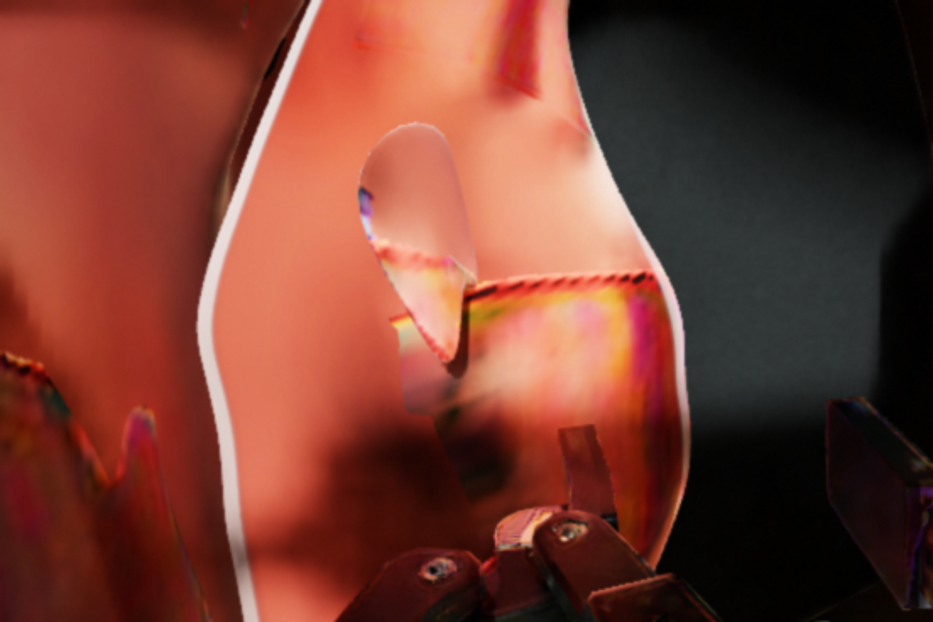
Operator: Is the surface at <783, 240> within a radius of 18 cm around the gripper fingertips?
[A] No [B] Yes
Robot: B
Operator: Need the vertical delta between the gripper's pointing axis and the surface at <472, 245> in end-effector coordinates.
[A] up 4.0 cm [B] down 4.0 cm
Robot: A
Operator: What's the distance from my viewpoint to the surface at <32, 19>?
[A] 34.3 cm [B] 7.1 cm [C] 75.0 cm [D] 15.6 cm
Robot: D
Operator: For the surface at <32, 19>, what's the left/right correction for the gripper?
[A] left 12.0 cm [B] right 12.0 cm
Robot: A
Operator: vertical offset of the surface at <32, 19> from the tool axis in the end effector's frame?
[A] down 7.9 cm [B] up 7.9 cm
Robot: B
